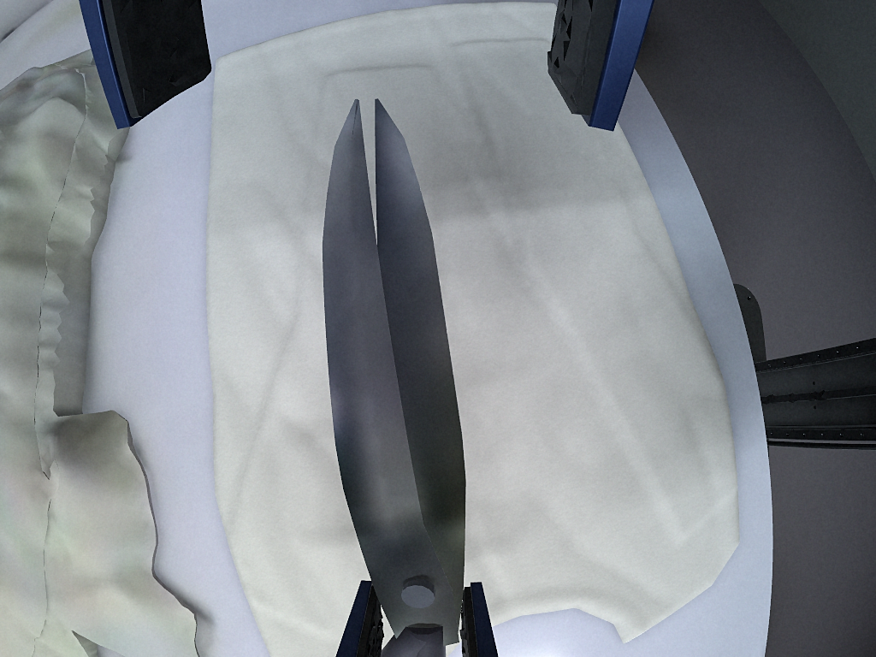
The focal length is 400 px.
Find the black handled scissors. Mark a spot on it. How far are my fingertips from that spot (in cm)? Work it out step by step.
Where the fingertips would meet: at (421, 610), depth ≈ 11.3 cm
Black handled scissors: at (411, 355), depth ≈ 10.0 cm
Ahead = object depth − fingertip depth = 10.0 − 11.3 = -1.3 cm
Right of the fingertips ≈ -0.1 cm
Down from the fingertips ≈ -8.9 cm
Distance = √(ahead² + right² + down²) = √((-1.3)² + (-0.1)² + (-8.9)²) = 9.0 cm
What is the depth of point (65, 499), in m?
0.19
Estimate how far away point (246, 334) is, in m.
0.26
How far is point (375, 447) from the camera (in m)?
0.10
